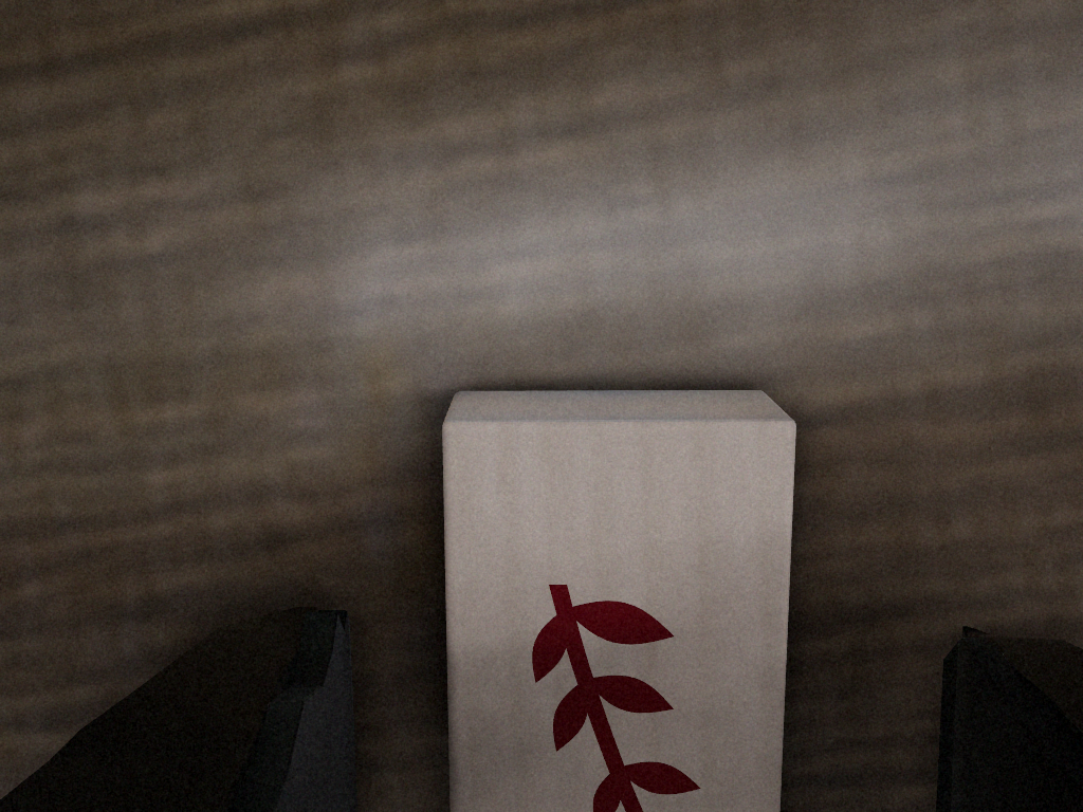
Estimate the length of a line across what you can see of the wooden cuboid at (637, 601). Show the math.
Actual size ≈ 2.8 cm
Endpoints: (446, 601), (788, 601)
Size in pixels = 788 - 446 = 342 px
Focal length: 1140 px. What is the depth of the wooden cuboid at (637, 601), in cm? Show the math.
Distance = focal length × actual size / size in pixels = 1140 × 2.8 / 342 = 9.3 cm
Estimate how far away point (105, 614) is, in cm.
11.0
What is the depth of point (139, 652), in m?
0.111
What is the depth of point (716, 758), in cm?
9.7
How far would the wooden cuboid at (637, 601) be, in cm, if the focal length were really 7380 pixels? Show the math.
Distance = focal length × actual size / size in pixels = 7380 × 2.8 / 342 = 60.4 cm
